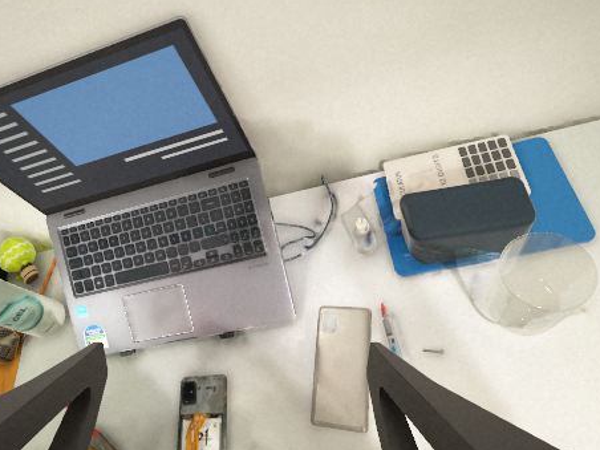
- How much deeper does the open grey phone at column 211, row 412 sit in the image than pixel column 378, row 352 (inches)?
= 17.6
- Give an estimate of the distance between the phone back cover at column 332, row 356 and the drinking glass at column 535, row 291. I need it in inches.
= 10.2
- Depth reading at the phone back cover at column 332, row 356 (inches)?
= 23.0
